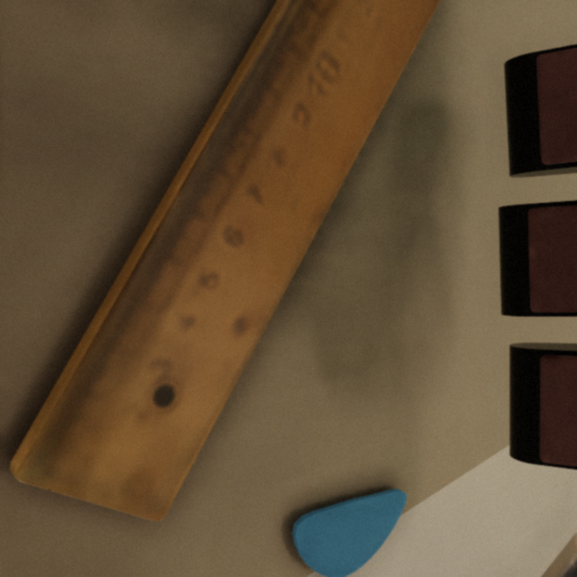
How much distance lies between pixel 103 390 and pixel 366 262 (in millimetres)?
75

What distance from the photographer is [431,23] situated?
0.539 ft

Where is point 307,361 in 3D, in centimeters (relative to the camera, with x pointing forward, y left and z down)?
(16.2, -0.5, 1.8)

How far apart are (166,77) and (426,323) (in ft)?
0.333

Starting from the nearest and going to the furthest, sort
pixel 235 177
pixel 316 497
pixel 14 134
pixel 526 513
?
pixel 14 134 < pixel 235 177 < pixel 316 497 < pixel 526 513

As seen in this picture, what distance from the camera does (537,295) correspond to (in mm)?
146

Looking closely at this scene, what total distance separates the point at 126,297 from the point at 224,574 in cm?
7.9

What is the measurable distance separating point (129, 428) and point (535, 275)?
94 mm

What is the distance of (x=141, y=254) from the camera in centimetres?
12.2

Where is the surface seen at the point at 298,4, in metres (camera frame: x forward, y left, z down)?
(0.132, -0.002, -0.058)

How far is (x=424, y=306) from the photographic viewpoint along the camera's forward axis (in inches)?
7.25

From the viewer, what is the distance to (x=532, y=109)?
0.143m

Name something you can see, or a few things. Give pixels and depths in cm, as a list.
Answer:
- long wooden ruler (240, 226): 13.4 cm

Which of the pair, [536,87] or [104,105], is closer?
[104,105]

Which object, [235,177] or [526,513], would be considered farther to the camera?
[526,513]

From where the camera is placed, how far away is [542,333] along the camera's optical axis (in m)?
0.224

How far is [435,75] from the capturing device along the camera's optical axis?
169mm

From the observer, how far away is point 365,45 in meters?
0.145
